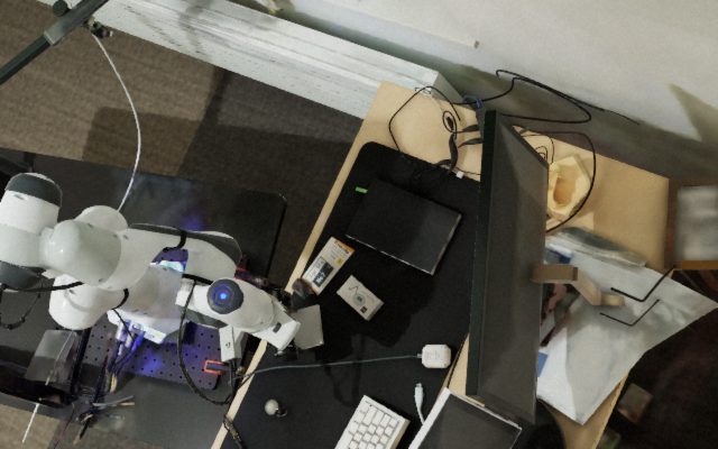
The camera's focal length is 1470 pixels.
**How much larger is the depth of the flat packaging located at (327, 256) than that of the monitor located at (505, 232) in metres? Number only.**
0.54

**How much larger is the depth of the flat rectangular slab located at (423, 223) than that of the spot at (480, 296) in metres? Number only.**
0.53

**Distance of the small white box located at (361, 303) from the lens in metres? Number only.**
3.08

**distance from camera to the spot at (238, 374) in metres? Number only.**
3.21

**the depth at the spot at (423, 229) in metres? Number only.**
3.07

